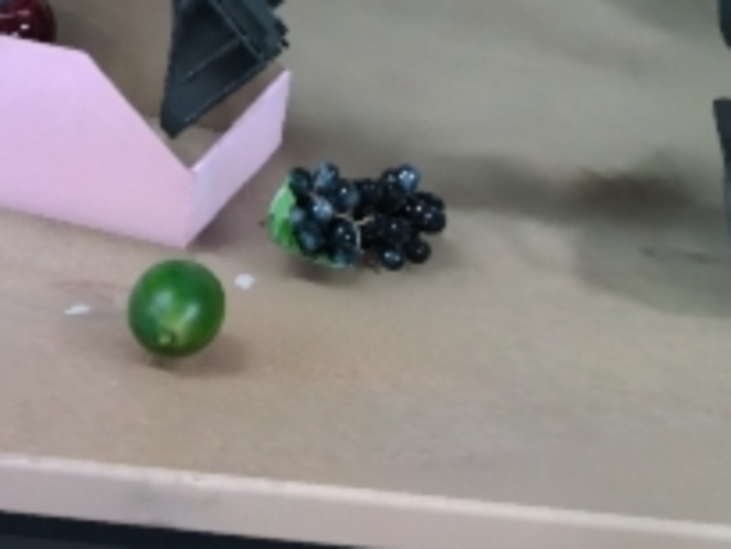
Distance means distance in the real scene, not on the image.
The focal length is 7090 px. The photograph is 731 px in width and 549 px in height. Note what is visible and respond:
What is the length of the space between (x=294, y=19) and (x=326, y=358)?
0.58m

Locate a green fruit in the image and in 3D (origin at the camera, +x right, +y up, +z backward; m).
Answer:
(172,322), at (-0.116, -0.029, -4.278)

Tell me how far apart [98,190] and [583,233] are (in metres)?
0.33

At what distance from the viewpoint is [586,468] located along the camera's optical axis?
4.25 metres

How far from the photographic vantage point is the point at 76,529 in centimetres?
426.9

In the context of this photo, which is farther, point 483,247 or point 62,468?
point 483,247

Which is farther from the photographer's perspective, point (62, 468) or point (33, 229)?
point (33, 229)

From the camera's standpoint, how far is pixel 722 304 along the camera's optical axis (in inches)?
177.72

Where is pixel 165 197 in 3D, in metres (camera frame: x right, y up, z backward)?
(-0.126, 0.048, -4.470)

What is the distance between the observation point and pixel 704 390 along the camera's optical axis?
4382 mm

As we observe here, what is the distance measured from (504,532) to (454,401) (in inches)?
6.08

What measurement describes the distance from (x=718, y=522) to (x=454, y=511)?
6.22 inches

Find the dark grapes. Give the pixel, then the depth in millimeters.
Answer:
(379,222), 4471 millimeters

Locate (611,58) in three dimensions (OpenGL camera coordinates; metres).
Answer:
(0.169, 0.149, -4.900)

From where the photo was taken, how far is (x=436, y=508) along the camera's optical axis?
417.8cm

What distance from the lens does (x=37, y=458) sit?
13.649ft

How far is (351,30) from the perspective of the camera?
488.6cm

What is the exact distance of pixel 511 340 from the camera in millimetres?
4416
